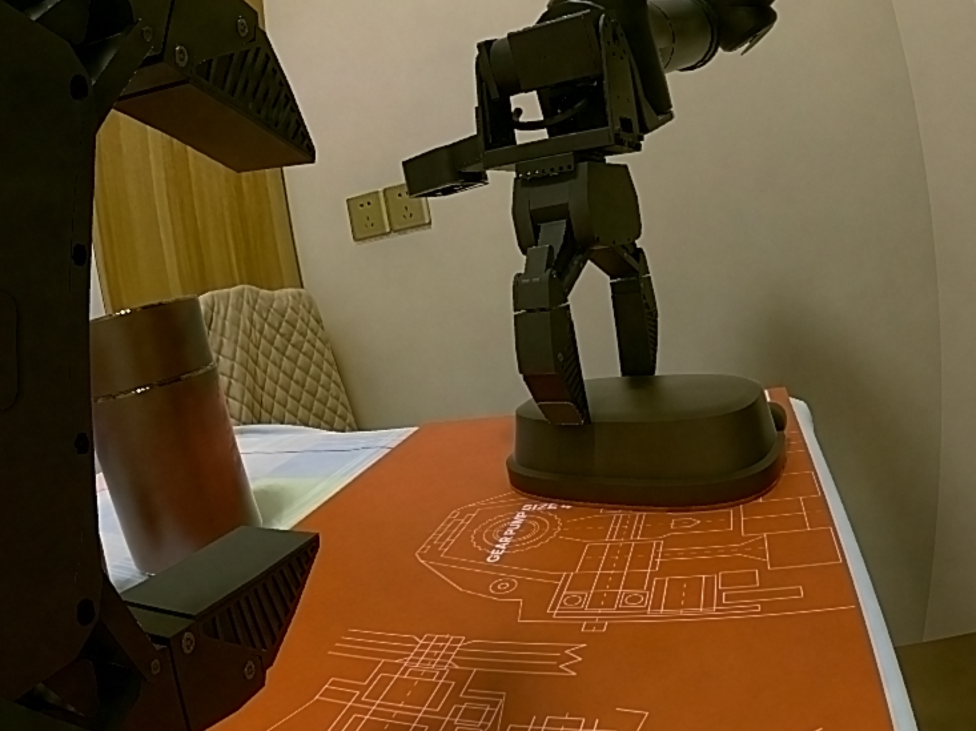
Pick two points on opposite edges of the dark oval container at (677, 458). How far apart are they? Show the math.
True size ≈ 18.1 cm
Edge pixels: (514, 443), (785, 443)
Size in the image = 785 - 514 = 271 px
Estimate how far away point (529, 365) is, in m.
0.358
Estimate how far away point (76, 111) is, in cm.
6.1
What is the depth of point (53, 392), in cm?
6.1
